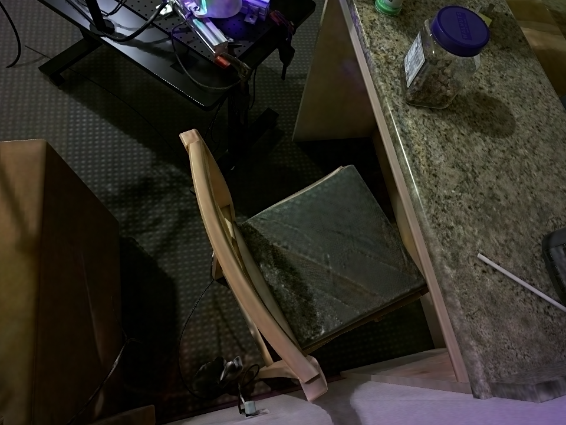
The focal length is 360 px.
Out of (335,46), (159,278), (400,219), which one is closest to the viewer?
(335,46)

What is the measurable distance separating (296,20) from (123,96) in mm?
1082

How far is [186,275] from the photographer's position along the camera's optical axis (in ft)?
5.09

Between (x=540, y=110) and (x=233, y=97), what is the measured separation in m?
0.85

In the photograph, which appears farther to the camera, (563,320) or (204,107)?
(204,107)

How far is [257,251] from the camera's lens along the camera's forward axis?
0.99m

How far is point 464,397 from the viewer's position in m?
0.62

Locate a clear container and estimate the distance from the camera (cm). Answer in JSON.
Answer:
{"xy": [420, 78], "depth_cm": 72.9}

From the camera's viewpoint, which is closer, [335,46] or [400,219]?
[335,46]

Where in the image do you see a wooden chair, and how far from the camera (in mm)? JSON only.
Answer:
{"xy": [321, 260], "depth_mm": 963}

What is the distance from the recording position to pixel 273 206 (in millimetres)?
1079

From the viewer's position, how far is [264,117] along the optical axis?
1.80 m

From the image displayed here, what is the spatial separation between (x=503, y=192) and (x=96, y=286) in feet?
3.83

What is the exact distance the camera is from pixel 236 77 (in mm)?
1056

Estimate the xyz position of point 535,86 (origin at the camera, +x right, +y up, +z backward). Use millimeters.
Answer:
(664, 331, -882)

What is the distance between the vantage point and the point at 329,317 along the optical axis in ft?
3.04

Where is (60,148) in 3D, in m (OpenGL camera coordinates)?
(-1.007, 0.291, -1.710)

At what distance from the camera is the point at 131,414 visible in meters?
1.07

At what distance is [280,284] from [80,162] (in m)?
1.25
